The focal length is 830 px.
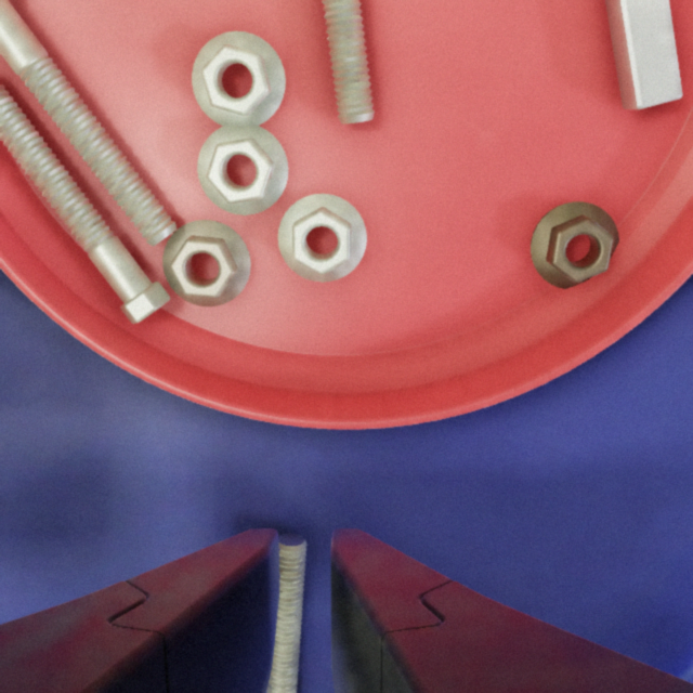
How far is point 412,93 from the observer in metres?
0.125

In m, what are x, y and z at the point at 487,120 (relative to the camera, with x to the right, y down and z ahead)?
(0.022, -0.034, 0.127)

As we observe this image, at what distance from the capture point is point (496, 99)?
0.413 feet

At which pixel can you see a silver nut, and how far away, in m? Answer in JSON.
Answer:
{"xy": [297, 245], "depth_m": 0.126}

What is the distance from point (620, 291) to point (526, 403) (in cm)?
2.5

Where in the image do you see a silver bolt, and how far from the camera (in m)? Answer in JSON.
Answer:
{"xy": [347, 15], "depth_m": 0.117}

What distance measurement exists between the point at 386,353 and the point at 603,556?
0.184 ft

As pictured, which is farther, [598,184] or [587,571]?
[587,571]

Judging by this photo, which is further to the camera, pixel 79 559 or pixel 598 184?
pixel 79 559

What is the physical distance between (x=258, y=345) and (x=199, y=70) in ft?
0.143

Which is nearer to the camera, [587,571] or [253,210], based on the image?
[253,210]

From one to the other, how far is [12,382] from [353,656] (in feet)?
0.277

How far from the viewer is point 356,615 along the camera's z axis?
0.081 metres

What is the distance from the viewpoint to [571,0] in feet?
0.400

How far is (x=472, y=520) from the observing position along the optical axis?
0.488 feet

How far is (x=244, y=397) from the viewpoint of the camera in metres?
0.131

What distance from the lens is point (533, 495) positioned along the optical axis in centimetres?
14.7

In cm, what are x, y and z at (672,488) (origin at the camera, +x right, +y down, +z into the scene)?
(5.8, 2.5, 14.7)

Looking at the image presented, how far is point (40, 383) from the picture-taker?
0.141 m
